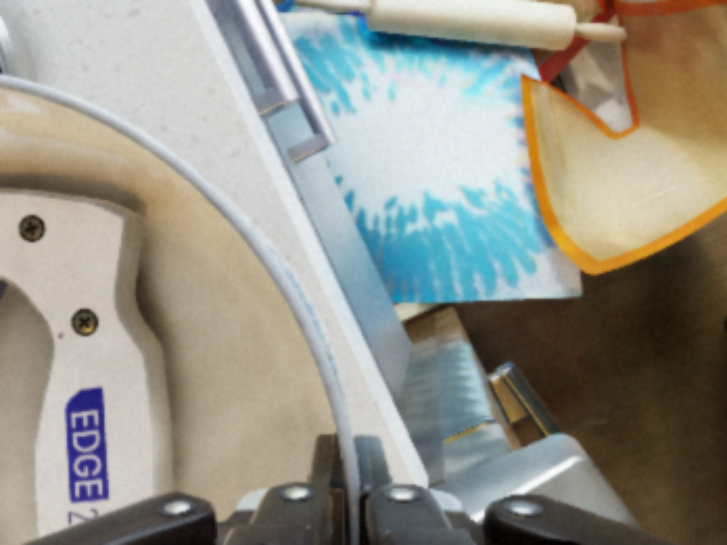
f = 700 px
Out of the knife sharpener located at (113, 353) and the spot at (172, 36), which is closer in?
the knife sharpener located at (113, 353)
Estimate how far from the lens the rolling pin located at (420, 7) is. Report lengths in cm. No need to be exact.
about 84 centimeters
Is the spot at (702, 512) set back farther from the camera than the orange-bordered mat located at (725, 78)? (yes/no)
yes
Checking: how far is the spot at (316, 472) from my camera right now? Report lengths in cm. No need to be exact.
about 13 centimeters
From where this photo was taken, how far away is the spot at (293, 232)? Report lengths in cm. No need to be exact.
about 28 centimeters
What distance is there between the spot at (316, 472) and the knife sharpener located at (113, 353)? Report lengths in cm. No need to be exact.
about 8 centimeters
